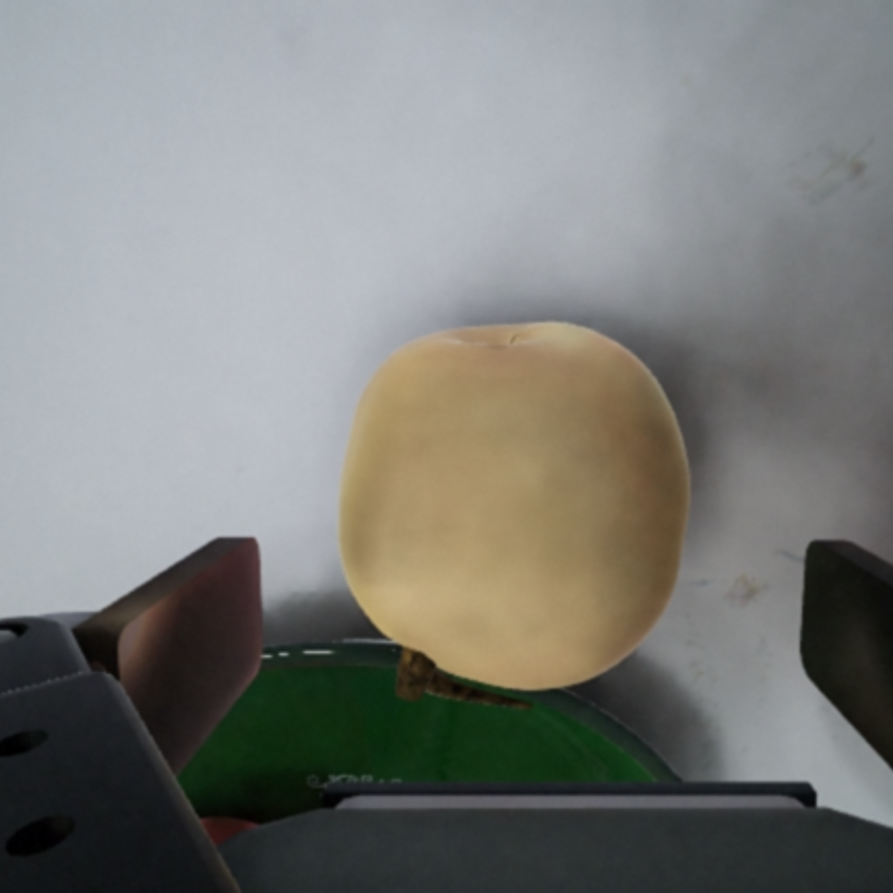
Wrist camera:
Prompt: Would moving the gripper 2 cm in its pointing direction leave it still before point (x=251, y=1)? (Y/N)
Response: Y

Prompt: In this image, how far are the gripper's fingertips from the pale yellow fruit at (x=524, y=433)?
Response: 25 mm

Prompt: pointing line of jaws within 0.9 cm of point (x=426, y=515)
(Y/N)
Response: N

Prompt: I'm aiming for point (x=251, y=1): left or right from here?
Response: left

